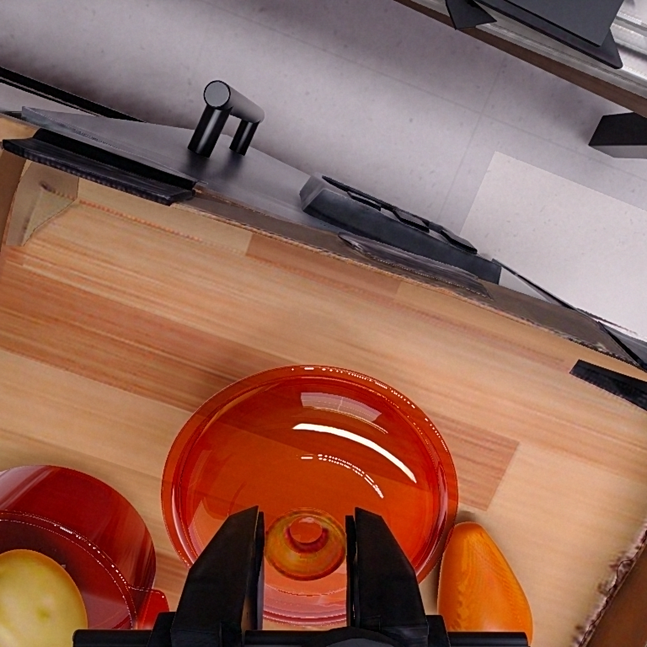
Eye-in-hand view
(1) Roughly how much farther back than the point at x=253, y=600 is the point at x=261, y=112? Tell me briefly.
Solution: Approximately 33.1 cm.
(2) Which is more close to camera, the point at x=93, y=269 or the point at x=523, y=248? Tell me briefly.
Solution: Closer: the point at x=93, y=269
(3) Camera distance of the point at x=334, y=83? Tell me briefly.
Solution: Looks like 70.8 cm.
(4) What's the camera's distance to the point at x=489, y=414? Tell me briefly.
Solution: Somewhere near 23.8 cm.
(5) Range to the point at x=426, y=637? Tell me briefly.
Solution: Around 13.4 cm.
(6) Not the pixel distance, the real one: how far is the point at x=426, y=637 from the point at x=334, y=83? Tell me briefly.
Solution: About 65.8 cm.
